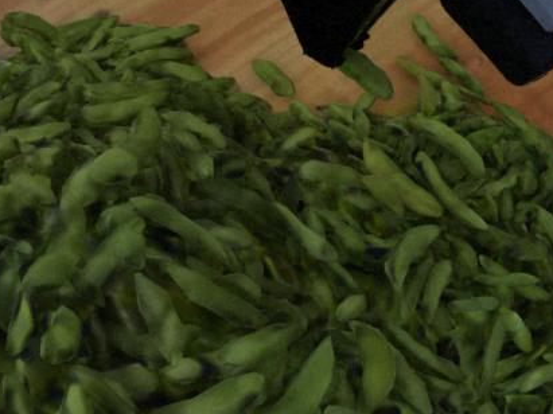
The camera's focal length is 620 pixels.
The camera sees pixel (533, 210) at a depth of 0.297 meters.
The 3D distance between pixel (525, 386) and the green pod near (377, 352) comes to 0.092 meters.
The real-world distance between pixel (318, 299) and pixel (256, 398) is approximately 0.077 meters.
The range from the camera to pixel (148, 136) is 0.265 meters.
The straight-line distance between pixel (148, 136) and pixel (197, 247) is 0.058 meters.
